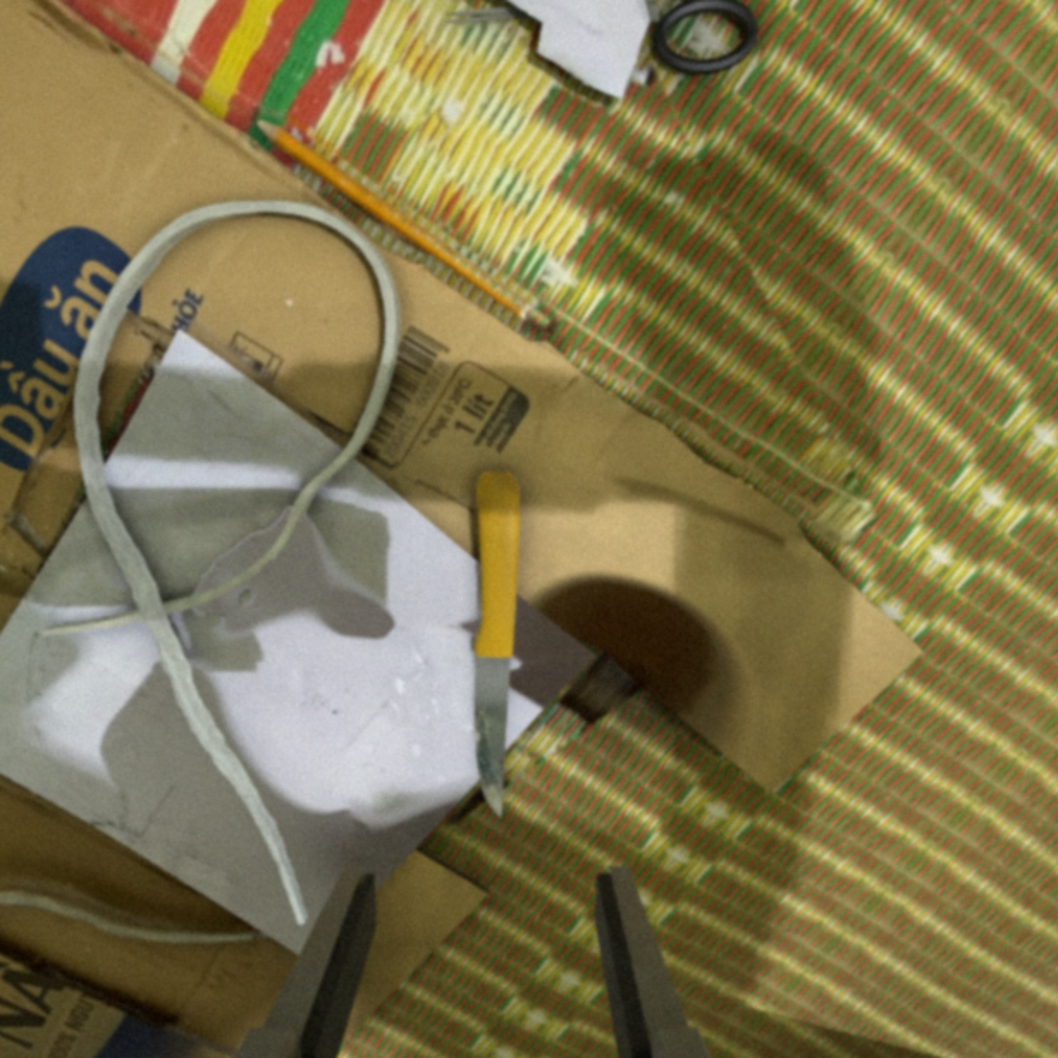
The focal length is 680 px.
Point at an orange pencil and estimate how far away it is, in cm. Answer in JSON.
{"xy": [348, 186], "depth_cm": 30.4}
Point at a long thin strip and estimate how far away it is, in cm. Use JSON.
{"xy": [227, 766], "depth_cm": 35.6}
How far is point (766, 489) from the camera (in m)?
0.35
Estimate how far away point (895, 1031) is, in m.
0.45
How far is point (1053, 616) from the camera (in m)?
0.37
